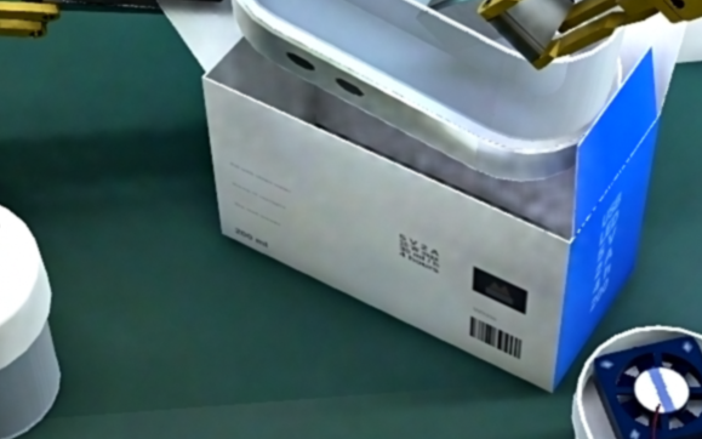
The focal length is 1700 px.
So how far away from us is the surface at (x=188, y=320) in this picture? Measure in meters. Answer: 0.820 meters
Please report the distance between the lens and the surface at (x=631, y=10). Measure in meters. Answer: 0.569 meters
Looking at this photo, what's the depth of the translucent white container near (x=361, y=96)? Measure in meters. Answer: 0.723 meters
